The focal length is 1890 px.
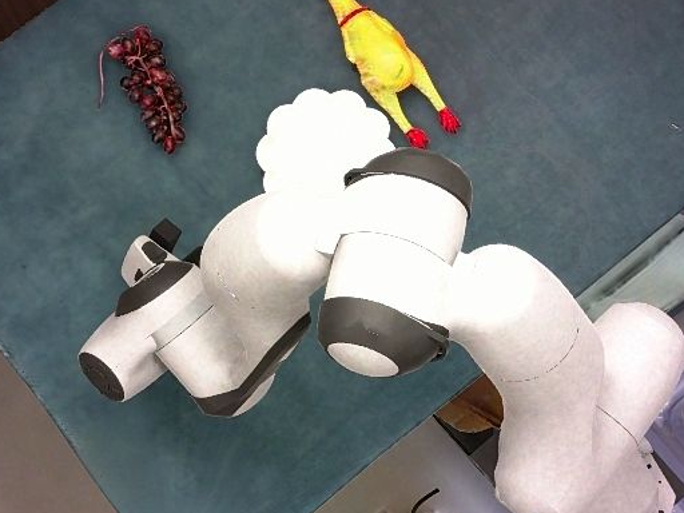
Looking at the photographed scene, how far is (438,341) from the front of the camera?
169.0 cm

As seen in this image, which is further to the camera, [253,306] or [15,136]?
[15,136]

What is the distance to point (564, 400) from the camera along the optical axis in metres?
1.80

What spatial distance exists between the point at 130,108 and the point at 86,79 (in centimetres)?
6.8

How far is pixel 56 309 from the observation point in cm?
231.6

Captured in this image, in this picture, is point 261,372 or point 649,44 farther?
point 649,44

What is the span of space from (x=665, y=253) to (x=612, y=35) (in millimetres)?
381

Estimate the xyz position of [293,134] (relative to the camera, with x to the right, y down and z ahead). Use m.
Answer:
(-0.061, -0.152, 2.355)

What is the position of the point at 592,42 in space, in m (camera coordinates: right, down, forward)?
(0.315, -0.269, 2.383)

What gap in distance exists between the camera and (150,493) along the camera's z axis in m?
2.27

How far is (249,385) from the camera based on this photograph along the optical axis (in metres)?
1.98

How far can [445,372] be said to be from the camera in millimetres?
2299

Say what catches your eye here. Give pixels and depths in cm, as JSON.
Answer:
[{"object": "yellow rubber chicken", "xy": [368, 44], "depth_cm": 231.6}]

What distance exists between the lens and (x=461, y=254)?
1721 mm

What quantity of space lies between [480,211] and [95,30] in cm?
53.6

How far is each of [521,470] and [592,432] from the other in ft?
0.28

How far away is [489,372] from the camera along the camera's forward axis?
1771mm

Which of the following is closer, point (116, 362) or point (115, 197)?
point (116, 362)
